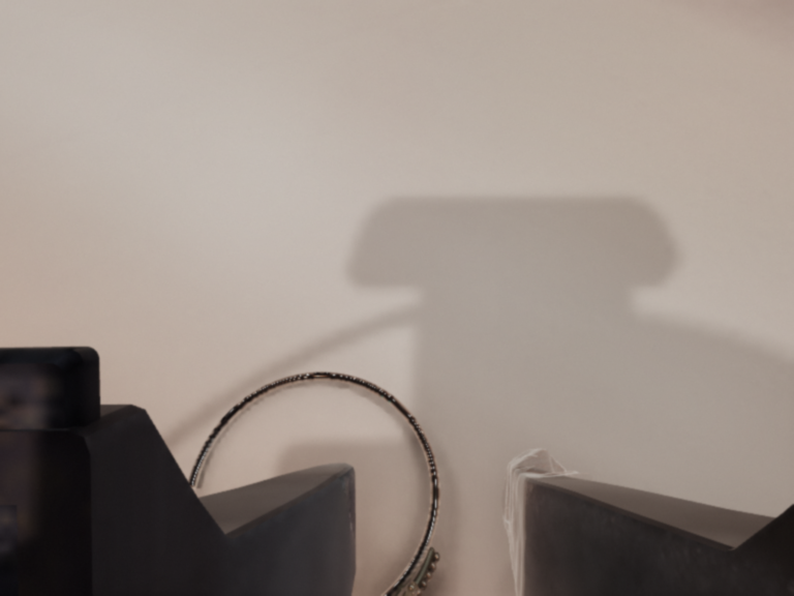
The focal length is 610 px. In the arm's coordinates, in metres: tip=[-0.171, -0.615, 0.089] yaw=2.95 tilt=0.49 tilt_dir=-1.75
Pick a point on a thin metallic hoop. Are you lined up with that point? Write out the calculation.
Thin metallic hoop: at (193, 476)
Spot straight below the gripper: (423, 530)
Gap right in the picture: about -0.049 m
Gap up in the picture: about 0.010 m
Picture right, in the arm's axes = (cos(yaw), sin(yaw)) = (cos(2.95), sin(2.95)) = (-0.982, 0.190)
Picture up, in the arm's axes = (-sin(yaw), cos(yaw)) = (-0.190, -0.982)
Move = gap right * picture right + gap up * picture up = -0.049 * (-0.982, 0.190) + 0.010 * (-0.190, -0.982) = (0.046, -0.019) m
Goal = tip + move = (-0.171, -0.615) + (0.046, -0.019) = (-0.125, -0.634) m
Length of the move = sqrt(0.046^2 + (-0.019)^2) = 0.050 m
Lined up (within 0.02 m)? 0.050 >= 0.02, so no
